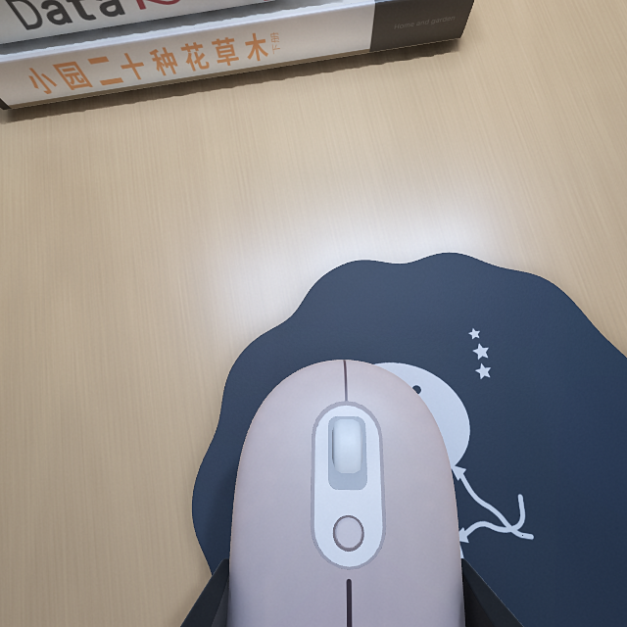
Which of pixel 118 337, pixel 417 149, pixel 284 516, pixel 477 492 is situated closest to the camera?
pixel 284 516

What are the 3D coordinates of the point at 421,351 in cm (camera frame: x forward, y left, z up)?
(18.7, -5.0, -1.8)

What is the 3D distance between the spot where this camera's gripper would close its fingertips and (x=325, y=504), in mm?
29

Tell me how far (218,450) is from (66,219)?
5.67 inches

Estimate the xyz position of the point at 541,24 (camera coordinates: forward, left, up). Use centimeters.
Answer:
(23.2, -13.2, 16.8)

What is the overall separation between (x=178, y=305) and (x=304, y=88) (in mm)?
140

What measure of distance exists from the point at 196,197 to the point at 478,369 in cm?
16.5

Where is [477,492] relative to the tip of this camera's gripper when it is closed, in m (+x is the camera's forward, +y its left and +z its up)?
(0.061, -0.062, -0.005)

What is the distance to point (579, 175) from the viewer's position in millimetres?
209

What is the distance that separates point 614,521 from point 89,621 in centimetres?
22.4

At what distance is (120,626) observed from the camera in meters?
0.167

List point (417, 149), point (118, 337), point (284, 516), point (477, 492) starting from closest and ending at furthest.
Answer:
1. point (284, 516)
2. point (477, 492)
3. point (118, 337)
4. point (417, 149)

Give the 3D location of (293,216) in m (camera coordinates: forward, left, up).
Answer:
(0.208, 0.010, 0.050)

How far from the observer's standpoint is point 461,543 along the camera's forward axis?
0.551ft

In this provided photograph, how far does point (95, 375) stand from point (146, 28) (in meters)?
0.173

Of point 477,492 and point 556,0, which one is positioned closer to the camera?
point 477,492

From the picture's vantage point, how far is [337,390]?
109 millimetres

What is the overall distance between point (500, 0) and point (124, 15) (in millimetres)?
210

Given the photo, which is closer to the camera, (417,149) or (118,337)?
(118,337)

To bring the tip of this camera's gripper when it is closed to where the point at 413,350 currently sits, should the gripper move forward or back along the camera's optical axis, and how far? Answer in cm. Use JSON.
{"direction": "forward", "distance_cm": 7.5}

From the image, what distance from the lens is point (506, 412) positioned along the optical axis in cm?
18.0

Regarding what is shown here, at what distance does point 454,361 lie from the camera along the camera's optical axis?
0.609 ft

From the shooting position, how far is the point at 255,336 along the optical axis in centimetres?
19.4

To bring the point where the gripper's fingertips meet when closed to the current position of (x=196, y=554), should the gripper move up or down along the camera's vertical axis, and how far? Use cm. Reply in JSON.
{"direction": "down", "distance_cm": 3.1}

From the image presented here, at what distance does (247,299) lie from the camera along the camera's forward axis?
198 millimetres

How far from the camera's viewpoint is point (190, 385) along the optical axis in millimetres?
189
